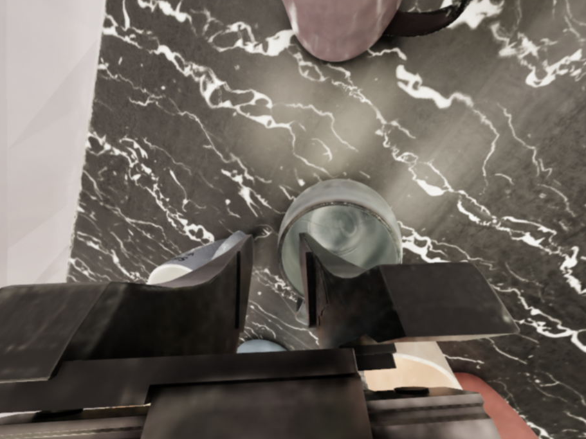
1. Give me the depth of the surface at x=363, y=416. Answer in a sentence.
From where the picture was taken, the surface at x=363, y=416 is about 0.9 inches away.
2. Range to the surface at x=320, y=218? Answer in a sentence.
Seen from the camera, the surface at x=320, y=218 lies at a depth of 7.8 inches.
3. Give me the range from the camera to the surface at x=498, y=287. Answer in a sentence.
The surface at x=498, y=287 has a depth from the camera of 7.3 inches.
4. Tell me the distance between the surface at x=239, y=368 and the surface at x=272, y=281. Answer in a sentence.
The surface at x=239, y=368 and the surface at x=272, y=281 are 8.9 inches apart.
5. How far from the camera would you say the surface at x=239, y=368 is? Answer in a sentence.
Along the camera's viewing axis, the surface at x=239, y=368 is 1.0 inches out.
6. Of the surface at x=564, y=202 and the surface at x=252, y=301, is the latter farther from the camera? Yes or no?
yes
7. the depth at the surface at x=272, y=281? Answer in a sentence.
From the lens, the surface at x=272, y=281 is about 9.5 inches away.
